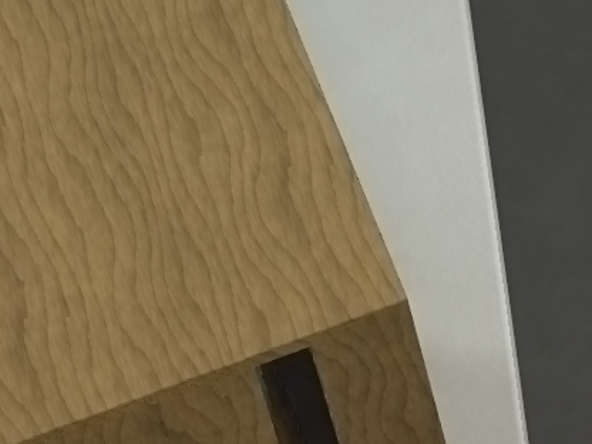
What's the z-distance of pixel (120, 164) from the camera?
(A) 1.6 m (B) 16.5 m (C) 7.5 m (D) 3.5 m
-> (A)
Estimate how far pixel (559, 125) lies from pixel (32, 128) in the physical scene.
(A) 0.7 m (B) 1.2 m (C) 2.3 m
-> (B)
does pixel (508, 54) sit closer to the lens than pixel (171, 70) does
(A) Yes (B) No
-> (B)
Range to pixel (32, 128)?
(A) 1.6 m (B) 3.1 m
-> (A)
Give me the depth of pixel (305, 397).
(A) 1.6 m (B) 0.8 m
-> (A)
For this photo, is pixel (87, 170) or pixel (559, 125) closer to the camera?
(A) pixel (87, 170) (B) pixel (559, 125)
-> (A)
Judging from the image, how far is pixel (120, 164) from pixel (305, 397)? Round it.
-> 0.1 m
